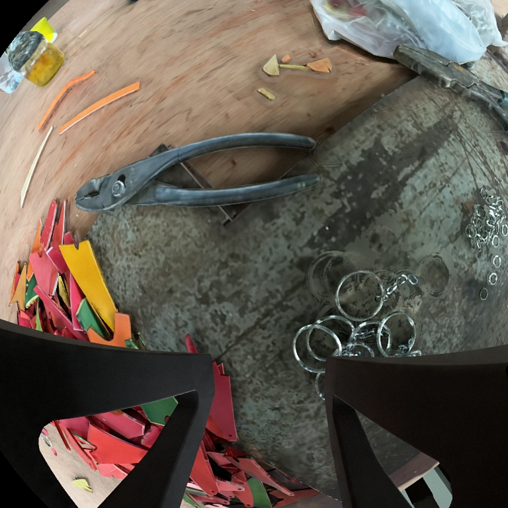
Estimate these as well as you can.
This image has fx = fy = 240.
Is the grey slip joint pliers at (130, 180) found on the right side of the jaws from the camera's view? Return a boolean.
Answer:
False
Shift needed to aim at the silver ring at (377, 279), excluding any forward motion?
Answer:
52 mm to the right; 26 mm up
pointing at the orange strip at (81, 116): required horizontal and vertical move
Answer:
192 mm to the left; 170 mm up
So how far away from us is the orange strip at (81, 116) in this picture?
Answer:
141 mm
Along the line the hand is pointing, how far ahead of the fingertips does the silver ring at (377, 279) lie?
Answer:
51 mm
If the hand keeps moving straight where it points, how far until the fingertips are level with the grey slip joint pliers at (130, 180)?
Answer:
47 mm
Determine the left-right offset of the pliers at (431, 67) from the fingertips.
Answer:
107 mm to the right
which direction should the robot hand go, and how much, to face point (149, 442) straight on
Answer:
89 mm to the left; 90 mm down
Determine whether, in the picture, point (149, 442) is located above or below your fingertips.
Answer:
Below
